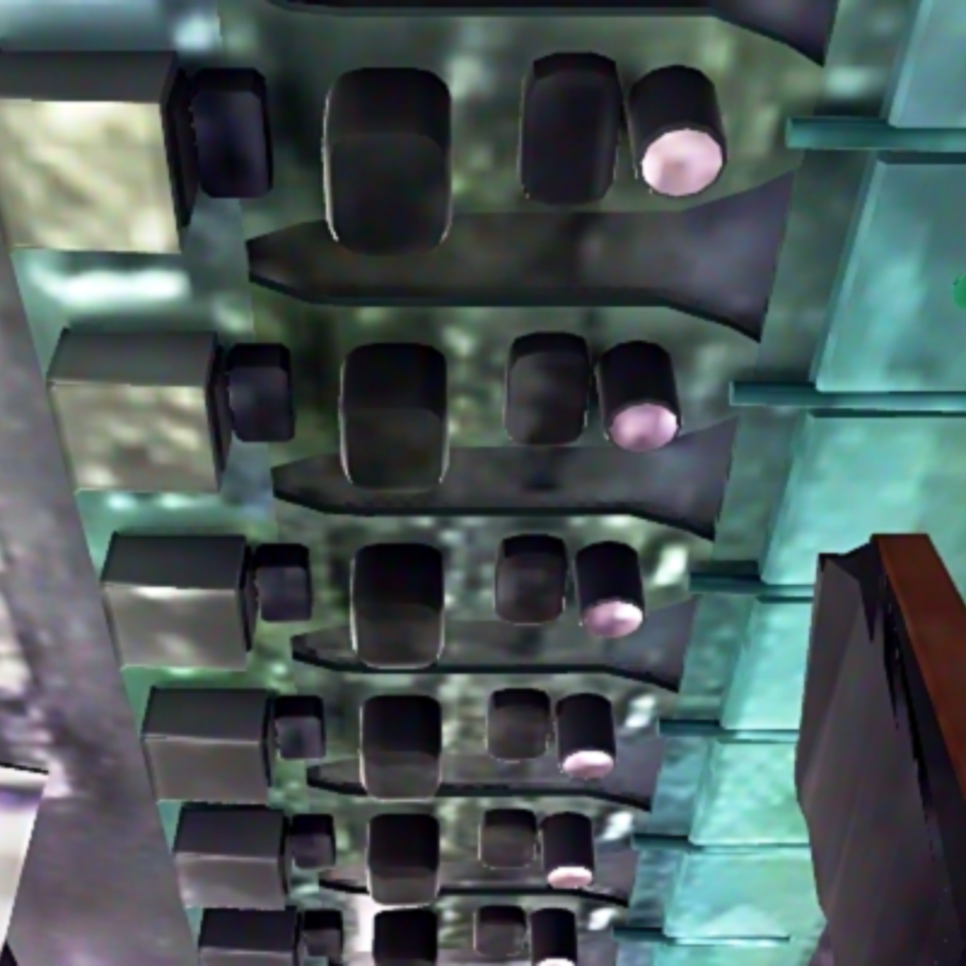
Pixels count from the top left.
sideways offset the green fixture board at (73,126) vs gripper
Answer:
left by 2.0 cm
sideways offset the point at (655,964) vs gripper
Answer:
right by 4.1 cm
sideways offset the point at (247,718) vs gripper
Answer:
left by 1.5 cm
